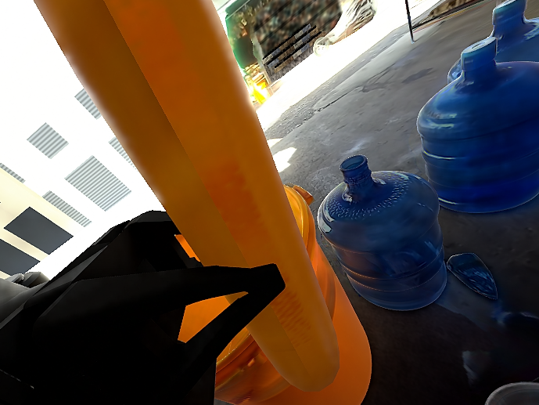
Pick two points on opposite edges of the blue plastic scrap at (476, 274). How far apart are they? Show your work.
True span ≈ 7.1 cm
Edges: (467, 285), (485, 266)
Apparent span = sqrt((485 - 467)^2 + (285 - 266)^2) = 26 px
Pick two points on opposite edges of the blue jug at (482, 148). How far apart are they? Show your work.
True span ≈ 47.2 cm
Edges: (482, 40), (482, 213)
Apparent span = 213 - 40 = 173 px
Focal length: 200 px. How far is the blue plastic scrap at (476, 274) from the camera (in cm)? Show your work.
Depth = focal length * true span / apparent span = 200 * 7.1 / 26 = 54.6 cm
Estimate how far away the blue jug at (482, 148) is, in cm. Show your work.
Depth = focal length * true span / apparent span = 200 * 47.2 / 173 = 54.6 cm
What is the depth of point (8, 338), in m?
0.069
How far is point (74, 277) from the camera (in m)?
0.079
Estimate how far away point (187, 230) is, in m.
0.075
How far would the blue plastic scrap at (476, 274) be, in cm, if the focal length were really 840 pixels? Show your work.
Depth = focal length * true span / apparent span = 840 * 7.1 / 26 = 229.4 cm
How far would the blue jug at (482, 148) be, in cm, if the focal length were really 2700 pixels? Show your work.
Depth = focal length * true span / apparent span = 2700 * 47.2 / 173 = 736.6 cm
